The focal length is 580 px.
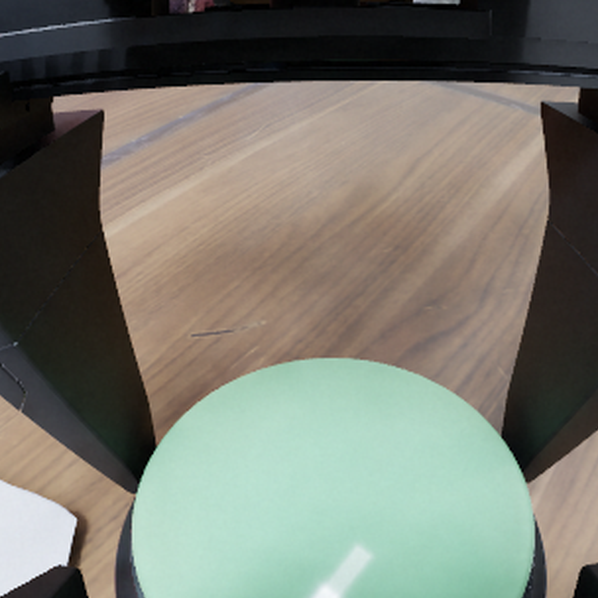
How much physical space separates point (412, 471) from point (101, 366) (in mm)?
54

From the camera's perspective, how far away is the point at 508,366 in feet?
0.866

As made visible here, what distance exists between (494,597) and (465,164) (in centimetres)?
37.4

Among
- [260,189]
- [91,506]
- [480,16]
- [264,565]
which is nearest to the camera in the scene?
[480,16]

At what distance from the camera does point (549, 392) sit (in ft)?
0.303

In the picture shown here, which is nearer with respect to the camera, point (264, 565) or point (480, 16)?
point (480, 16)

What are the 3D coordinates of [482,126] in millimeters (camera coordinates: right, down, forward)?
(157, -145, 458)

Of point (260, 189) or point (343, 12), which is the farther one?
point (260, 189)

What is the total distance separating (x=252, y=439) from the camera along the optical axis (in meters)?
0.095

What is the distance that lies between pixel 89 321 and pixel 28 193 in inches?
0.98

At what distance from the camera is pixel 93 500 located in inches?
8.46

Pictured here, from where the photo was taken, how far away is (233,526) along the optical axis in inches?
3.29

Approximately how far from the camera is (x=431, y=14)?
0.054 meters

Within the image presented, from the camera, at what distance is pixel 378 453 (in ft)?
0.298

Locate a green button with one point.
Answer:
[280, 593]

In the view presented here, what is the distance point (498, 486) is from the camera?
0.090 m

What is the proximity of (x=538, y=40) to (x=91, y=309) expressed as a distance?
0.263 feet

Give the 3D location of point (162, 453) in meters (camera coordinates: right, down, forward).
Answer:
(-0.024, 0.028, 0.100)
